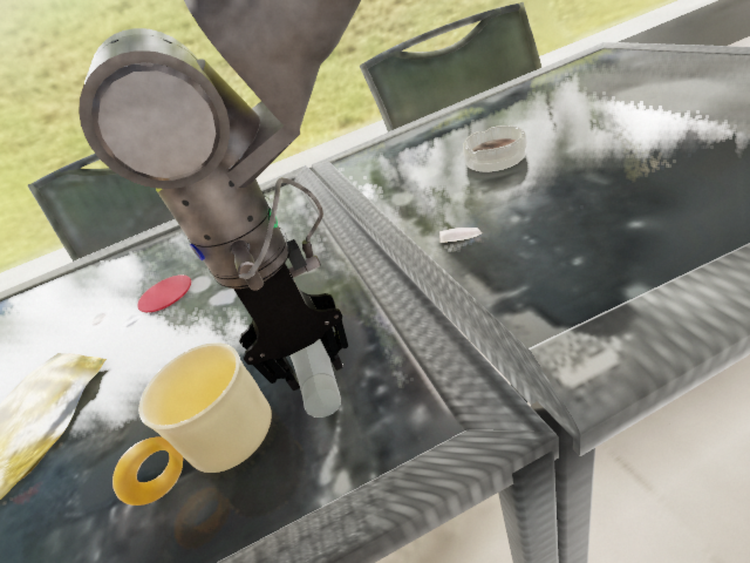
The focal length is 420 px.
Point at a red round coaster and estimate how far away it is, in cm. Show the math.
Pixel: (169, 286)
Edge pixels: (137, 307), (190, 280)
Apparent span = √((190 - 137)² + (307 - 280)²) = 59 px
True span ≈ 9.0 cm
Distance = focal length · true span / apparent span = 420 · 9.0 / 59 = 64.1 cm
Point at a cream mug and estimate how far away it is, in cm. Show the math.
Pixel: (191, 387)
Edge pixels: (155, 375), (204, 472)
Apparent span = √((204 - 155)² + (472 - 375)²) = 109 px
True span ≈ 9.9 cm
Distance = focal length · true span / apparent span = 420 · 9.9 / 109 = 38.1 cm
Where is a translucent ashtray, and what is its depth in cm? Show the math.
Pixel: (503, 153)
Edge pixels: (463, 155), (527, 142)
Apparent span = √((527 - 463)² + (155 - 142)²) = 65 px
True span ≈ 10.3 cm
Distance = focal length · true span / apparent span = 420 · 10.3 / 65 = 66.6 cm
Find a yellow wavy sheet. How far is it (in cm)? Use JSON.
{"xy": [48, 384], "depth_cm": 55.1}
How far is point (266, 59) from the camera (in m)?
0.202
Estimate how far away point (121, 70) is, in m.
0.191
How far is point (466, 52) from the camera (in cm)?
114.8
